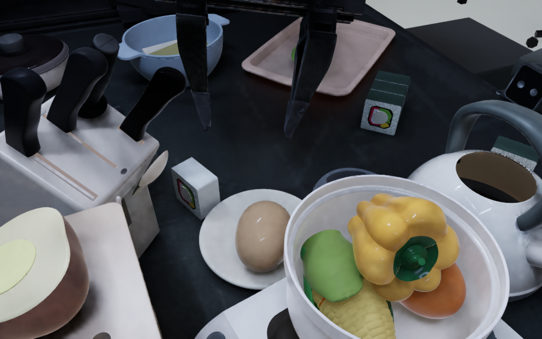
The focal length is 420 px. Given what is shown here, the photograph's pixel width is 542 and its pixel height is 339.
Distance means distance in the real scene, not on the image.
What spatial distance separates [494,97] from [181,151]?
1.232 ft

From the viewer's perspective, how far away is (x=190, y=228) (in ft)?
1.137

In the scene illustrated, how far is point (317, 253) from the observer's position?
0.235 meters

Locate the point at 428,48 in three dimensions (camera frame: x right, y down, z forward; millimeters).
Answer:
(227, -175, 602)

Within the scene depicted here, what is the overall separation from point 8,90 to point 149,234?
0.540ft

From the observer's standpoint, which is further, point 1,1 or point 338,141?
point 1,1

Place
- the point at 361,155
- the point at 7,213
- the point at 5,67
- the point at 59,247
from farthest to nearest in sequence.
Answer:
the point at 5,67, the point at 361,155, the point at 7,213, the point at 59,247

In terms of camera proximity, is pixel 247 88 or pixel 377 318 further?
pixel 247 88

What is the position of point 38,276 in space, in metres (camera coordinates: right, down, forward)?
(-0.080, 0.037, 0.143)

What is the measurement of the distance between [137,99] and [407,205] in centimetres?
37.8

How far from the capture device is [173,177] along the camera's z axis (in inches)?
13.88

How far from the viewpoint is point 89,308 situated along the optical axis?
0.172m

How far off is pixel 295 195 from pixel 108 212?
0.195m

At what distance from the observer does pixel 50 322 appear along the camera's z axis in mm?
144

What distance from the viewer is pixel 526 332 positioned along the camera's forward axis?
0.281 metres

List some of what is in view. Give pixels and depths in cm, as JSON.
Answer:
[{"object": "brown oval toy", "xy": [268, 215], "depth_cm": 29.7}, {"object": "toy knife", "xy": [165, 80], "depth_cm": 22.8}, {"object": "toy vegetable", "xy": [386, 236], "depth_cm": 19.3}]

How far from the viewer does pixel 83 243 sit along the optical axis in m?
0.197

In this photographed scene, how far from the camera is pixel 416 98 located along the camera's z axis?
49.9 centimetres
